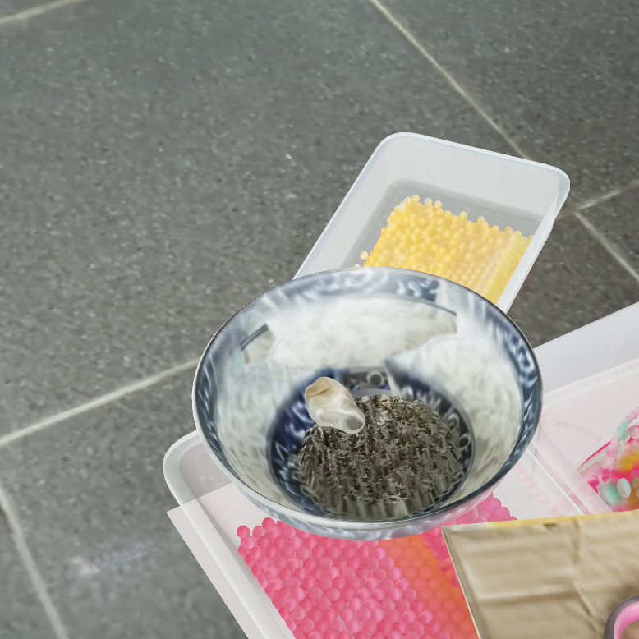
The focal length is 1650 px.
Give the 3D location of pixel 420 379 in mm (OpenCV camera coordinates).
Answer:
(37, 22, 610)

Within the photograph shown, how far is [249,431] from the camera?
1.930 feet

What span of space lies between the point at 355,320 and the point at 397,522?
0.366 ft

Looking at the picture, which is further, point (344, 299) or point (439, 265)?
point (439, 265)

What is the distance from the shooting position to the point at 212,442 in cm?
55.3

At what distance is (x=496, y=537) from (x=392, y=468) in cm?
9.6

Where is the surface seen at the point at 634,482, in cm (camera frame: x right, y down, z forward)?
(11.8, 6.1, 62.0)

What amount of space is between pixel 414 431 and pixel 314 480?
0.041m

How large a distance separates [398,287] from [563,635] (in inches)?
6.89

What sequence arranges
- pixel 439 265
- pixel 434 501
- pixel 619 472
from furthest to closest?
pixel 439 265 → pixel 619 472 → pixel 434 501

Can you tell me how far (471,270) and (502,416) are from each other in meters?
0.442

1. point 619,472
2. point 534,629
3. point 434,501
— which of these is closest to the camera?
point 534,629

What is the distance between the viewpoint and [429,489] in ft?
1.886

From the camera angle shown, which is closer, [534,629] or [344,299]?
[534,629]

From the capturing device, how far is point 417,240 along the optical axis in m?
1.039

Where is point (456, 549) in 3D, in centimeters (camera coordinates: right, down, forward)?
(4.0, 6.8, 48.9)

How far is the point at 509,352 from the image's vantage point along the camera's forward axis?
22.87 inches

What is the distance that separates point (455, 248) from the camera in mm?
1032

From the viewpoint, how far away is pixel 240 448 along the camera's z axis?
579 millimetres

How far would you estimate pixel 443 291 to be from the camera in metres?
0.599

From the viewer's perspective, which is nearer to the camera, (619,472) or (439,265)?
(619,472)

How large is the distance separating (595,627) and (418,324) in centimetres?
16.8

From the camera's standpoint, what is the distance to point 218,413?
57.5 cm
